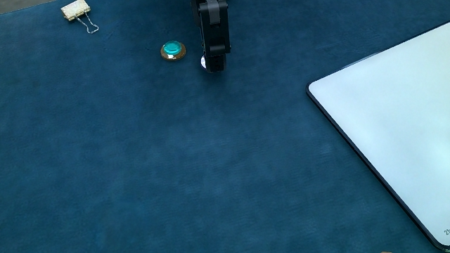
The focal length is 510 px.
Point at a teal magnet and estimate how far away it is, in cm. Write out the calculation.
Location: (170, 49)
Endpoints: (164, 47), (181, 47)
Size in pixels = 181 - 164 = 17 px
True size: about 2.1 cm
Distance = focal length * true size / size in pixels = 510 * 2.1 / 17 = 63.0 cm
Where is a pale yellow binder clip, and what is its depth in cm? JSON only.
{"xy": [68, 13], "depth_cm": 65.6}
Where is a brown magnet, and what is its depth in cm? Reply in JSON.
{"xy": [163, 55], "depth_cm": 60.7}
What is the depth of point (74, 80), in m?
0.598
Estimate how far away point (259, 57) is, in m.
0.605
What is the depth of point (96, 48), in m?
0.629
